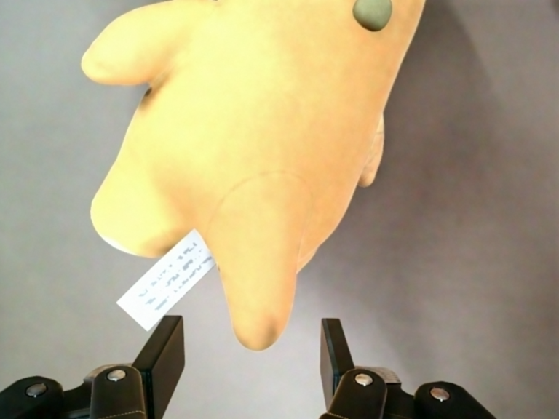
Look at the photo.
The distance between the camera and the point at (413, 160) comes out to 12.5 inches.
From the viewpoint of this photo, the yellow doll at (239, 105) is 7.2 inches away.
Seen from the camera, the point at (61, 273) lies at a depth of 13.2 inches.
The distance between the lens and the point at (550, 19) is 11.7 inches.
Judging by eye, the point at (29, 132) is 12.4 inches from the camera.
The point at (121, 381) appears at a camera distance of 4.2 inches.
